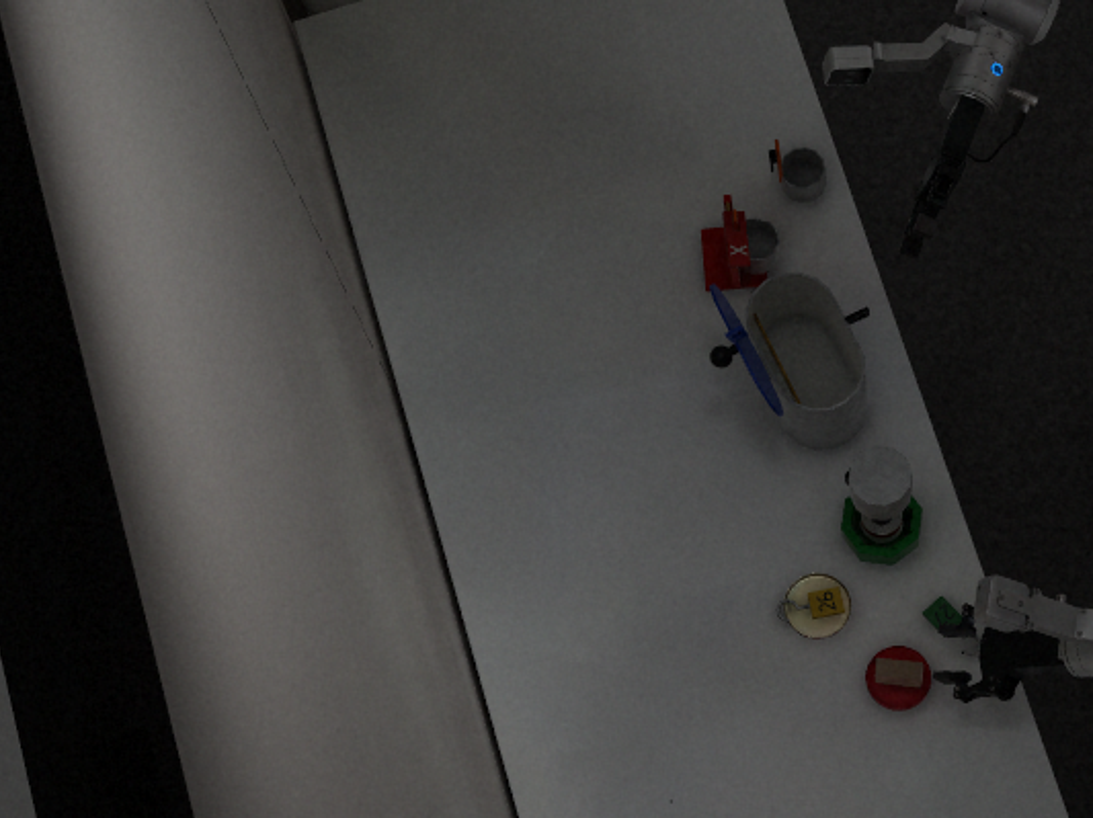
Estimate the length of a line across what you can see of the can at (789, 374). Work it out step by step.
True size ≈ 16.8 cm
Endpoints: (789, 273), (789, 436)
Size in pixels = 436 - 273 = 163 px
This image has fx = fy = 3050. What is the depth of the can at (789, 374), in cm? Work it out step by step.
Distance from the camera = focal length · true size / size in pixels = 3050 · 16.8 / 163 = 314.4 cm
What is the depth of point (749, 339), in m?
2.967
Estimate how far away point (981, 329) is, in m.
3.863
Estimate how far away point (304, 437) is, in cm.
206.3
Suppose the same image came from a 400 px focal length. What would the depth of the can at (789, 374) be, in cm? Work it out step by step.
Distance from the camera = focal length · true size / size in pixels = 400 · 16.8 / 163 = 41.2 cm
